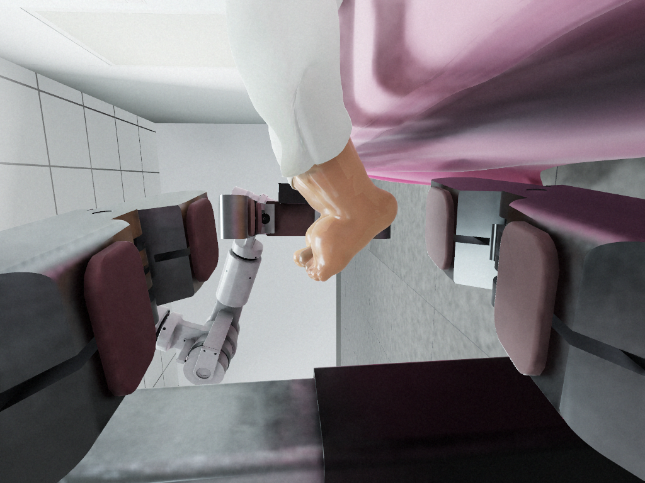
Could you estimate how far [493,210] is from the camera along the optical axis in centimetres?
10.6

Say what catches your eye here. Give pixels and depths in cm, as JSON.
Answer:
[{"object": "baby doll", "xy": [281, 38], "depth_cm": 13.1}]

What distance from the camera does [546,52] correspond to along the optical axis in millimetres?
125

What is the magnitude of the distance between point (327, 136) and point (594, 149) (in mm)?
536

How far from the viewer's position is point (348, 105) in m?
0.246

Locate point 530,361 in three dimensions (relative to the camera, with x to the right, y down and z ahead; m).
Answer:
(0.040, 0.023, 0.064)

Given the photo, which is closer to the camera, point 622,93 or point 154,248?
point 154,248

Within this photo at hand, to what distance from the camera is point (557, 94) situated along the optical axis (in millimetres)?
219

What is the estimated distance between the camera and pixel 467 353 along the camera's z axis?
1586 mm

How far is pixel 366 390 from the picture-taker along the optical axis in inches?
14.11

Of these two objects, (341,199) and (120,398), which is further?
(341,199)

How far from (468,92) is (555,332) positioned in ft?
0.542

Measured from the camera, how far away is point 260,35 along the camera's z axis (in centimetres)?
13.2

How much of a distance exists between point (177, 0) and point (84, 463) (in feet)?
6.439

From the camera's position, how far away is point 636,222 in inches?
2.16

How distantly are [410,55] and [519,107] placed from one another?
0.545 ft

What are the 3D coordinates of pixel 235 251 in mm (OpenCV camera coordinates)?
(-181, 20, 703)

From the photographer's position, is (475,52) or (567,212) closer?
(567,212)
